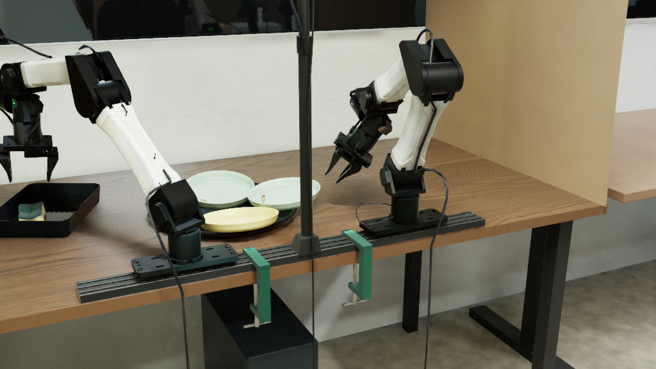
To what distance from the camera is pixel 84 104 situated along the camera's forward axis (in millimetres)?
1358

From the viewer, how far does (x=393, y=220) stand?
61.44 inches

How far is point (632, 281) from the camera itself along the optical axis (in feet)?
9.995

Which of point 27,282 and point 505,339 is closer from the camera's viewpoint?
point 27,282

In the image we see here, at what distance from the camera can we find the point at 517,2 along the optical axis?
6.381 feet

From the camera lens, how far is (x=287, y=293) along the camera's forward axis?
2432 mm

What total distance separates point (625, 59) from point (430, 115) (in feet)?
5.750

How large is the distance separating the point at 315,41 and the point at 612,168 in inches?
38.73

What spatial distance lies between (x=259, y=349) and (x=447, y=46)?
0.860 m

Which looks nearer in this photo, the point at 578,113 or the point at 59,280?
the point at 59,280

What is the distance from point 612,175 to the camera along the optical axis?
2.039 metres

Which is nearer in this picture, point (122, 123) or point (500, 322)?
point (122, 123)

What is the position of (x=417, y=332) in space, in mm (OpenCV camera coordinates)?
(335, 556, 2623)

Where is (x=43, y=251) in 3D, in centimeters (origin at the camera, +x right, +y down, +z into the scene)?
(-60.9, 14.3, 149.8)

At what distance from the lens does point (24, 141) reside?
155.1 cm

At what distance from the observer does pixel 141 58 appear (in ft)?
6.496

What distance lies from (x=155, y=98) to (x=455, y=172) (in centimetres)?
90.1

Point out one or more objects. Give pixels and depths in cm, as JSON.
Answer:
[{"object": "yellow plate", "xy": [255, 218], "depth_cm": 165.5}]
